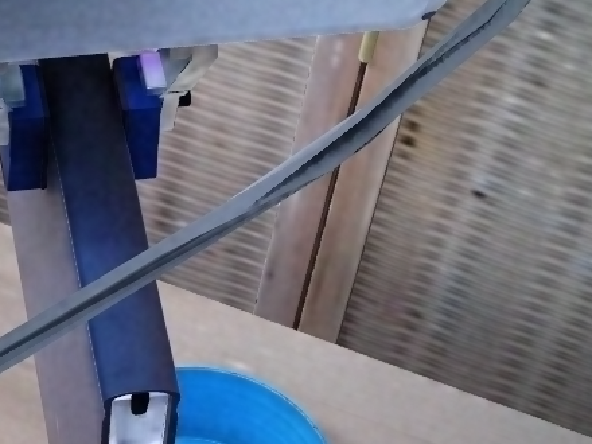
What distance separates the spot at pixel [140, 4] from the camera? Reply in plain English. Its depth is about 26.6 in.
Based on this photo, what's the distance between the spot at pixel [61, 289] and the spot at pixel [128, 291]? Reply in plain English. Around 12.2 in, point to point.
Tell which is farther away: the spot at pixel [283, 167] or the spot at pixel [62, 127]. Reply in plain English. The more distant is the spot at pixel [62, 127].
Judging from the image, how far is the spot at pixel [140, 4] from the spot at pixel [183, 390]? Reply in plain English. They're about 16.8 in apart.
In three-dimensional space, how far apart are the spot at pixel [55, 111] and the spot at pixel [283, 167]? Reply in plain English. 10.6 in
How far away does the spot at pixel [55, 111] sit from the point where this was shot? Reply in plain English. Maybe 28.4 in.
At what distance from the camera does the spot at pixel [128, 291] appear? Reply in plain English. About 16.9 in from the camera.
